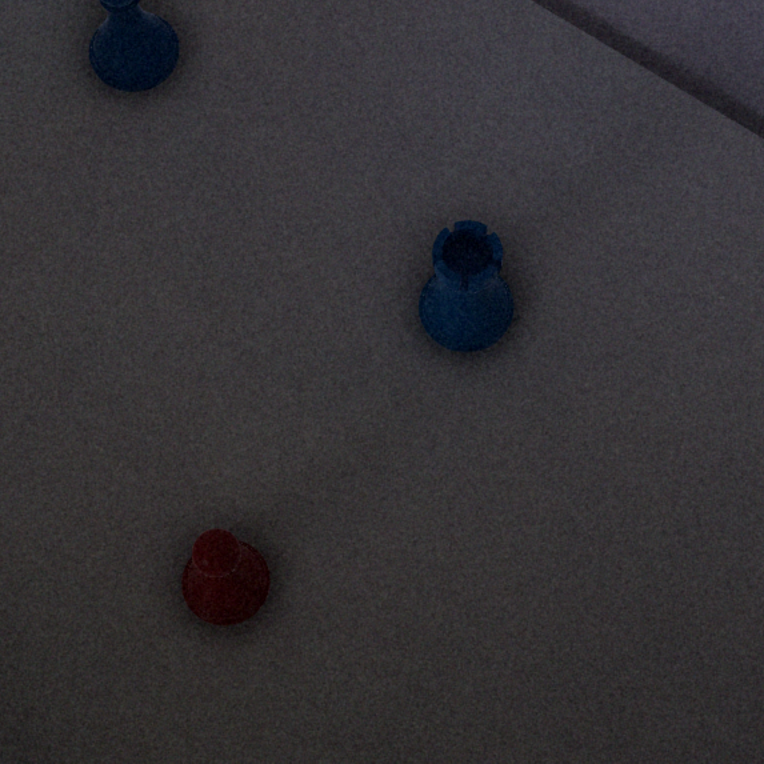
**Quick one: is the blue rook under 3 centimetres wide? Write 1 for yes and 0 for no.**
1

